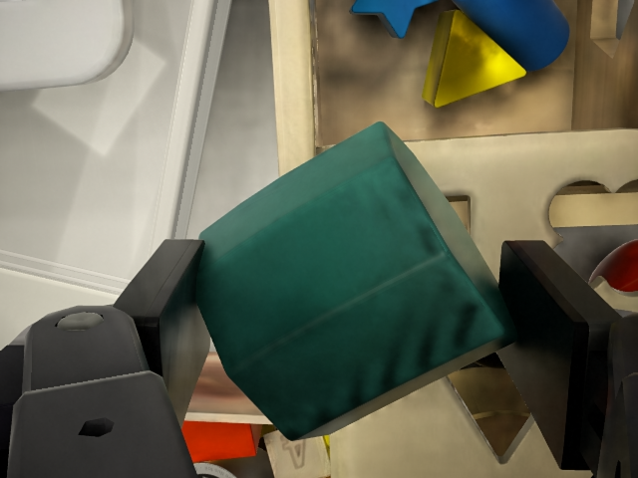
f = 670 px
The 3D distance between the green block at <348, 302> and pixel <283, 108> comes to 9.9 centimetres.
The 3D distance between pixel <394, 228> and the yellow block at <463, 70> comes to 19.5 centimetres.
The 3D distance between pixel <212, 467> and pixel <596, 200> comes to 21.7 centimetres.
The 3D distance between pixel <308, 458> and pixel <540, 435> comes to 14.5 centimetres.
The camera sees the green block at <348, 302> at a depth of 9.9 centimetres.
